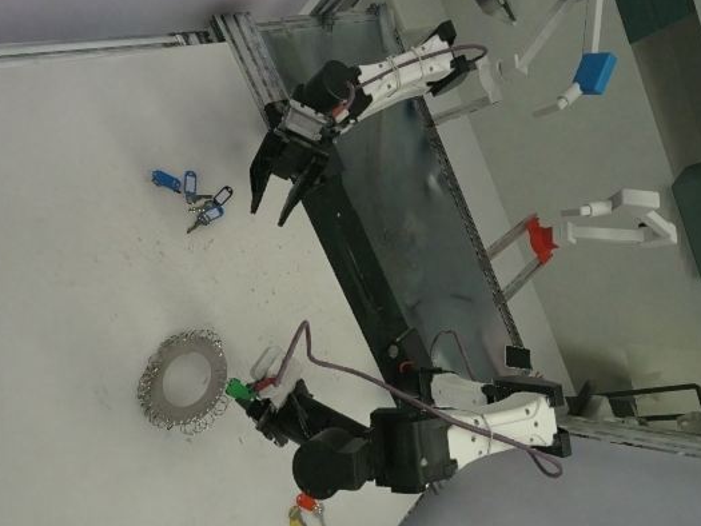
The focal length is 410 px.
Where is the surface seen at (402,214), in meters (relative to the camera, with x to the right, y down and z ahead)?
(0.136, -0.128, 1.086)

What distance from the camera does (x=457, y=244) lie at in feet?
3.962

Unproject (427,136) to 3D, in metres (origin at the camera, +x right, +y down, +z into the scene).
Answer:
(0.224, -0.366, 1.203)

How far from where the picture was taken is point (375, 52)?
1.122m

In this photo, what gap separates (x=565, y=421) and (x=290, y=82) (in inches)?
42.02

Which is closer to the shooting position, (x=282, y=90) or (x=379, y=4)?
(x=282, y=90)

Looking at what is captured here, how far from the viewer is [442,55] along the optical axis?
711 mm

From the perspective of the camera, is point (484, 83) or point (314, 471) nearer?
point (314, 471)

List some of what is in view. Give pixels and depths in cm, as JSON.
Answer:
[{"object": "grey round keyring", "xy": [216, 374], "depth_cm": 62.3}]

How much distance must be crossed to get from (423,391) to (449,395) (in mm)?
101

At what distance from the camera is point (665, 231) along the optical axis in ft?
4.165

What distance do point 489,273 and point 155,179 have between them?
0.985m

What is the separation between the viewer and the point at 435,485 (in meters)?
1.006

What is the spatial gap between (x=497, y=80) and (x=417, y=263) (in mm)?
756

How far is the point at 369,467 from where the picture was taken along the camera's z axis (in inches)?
16.76

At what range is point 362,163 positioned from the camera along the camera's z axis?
1.026 m

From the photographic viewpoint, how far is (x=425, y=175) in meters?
1.168

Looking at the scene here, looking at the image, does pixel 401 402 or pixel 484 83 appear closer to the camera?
pixel 401 402
